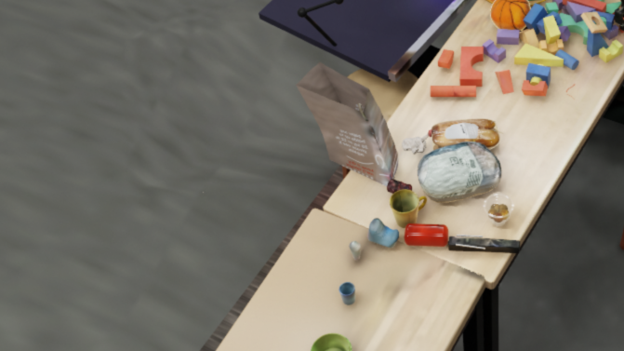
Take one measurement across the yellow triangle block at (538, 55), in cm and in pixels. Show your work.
Actual size ≈ 13.6 cm
Edge pixels: (516, 54), (556, 56)
Size in pixels = √((556 − 516)² + (56 − 54)²) = 40 px
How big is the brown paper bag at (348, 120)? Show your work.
Actual size ≈ 40.7 cm
Edge pixels: (323, 64), (376, 181)
Size in pixels = √((376 − 323)² + (181 − 64)²) = 128 px
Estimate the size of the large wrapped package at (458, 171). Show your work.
Actual size ≈ 25.3 cm
Edge pixels: (419, 182), (498, 160)
Size in pixels = √((498 − 419)² + (182 − 160)²) = 82 px
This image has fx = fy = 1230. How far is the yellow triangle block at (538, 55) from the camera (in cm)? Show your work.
Distance from the camera = focal length × actual size / size in pixels = 1230 × 13.6 / 40 = 418.2 cm
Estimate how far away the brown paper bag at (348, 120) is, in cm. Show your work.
Distance from the camera = focal length × actual size / size in pixels = 1230 × 40.7 / 128 = 391.1 cm
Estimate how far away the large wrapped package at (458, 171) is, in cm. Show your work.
Distance from the camera = focal length × actual size / size in pixels = 1230 × 25.3 / 82 = 379.5 cm
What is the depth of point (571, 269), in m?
4.841
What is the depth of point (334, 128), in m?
3.753
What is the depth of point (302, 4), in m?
4.524
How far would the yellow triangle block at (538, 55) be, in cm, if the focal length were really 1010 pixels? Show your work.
Distance from the camera = focal length × actual size / size in pixels = 1010 × 13.6 / 40 = 343.4 cm
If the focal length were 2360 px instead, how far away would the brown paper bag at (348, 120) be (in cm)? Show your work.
Distance from the camera = focal length × actual size / size in pixels = 2360 × 40.7 / 128 = 750.4 cm
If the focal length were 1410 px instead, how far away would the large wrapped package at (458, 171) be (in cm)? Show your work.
Distance from the camera = focal length × actual size / size in pixels = 1410 × 25.3 / 82 = 435.0 cm
